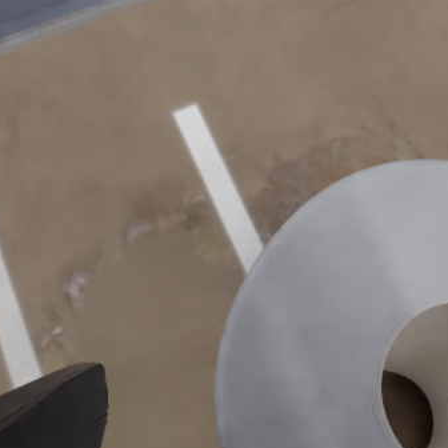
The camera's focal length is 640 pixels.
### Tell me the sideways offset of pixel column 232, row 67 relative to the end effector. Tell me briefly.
Best guess: 25mm left.

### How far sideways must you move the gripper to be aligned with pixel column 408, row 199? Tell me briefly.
Something like 28mm right.

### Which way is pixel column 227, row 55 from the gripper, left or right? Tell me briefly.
Going by the photo, left.

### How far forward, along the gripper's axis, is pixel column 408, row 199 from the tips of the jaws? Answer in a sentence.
That'd be 44mm.

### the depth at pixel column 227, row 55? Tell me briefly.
Close to 298mm.

